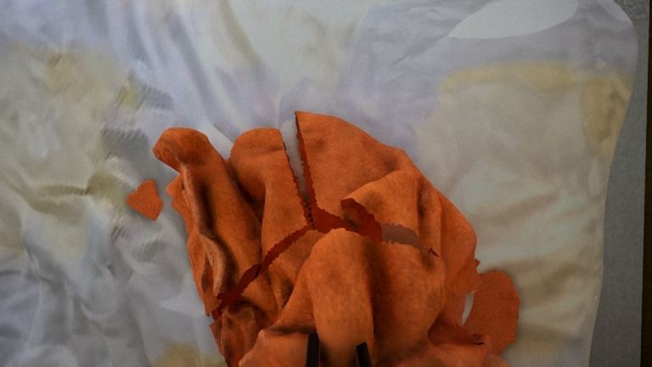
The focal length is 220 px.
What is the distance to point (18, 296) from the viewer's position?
375 mm

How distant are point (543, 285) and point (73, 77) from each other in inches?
30.36

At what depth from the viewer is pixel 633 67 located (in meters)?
0.289

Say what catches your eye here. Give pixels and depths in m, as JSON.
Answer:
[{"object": "orange cloth", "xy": [370, 276], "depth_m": 0.139}]

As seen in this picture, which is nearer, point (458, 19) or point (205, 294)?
point (205, 294)

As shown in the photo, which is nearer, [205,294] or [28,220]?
[205,294]

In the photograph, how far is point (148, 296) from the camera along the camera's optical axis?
1.084 feet

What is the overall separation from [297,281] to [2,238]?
59.7cm

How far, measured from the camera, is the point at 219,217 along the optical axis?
0.620 feet

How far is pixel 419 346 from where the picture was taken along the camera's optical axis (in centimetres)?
12.9

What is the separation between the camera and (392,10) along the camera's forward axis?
313 mm

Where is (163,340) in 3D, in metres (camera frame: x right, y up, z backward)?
(-0.242, -0.233, -0.321)

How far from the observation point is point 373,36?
0.305 meters

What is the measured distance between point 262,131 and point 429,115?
0.695ft

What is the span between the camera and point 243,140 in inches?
9.44

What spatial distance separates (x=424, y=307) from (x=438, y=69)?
291mm

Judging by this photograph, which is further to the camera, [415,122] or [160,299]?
[160,299]

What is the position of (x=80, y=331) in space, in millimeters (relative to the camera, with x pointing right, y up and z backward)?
(-394, -237, -345)
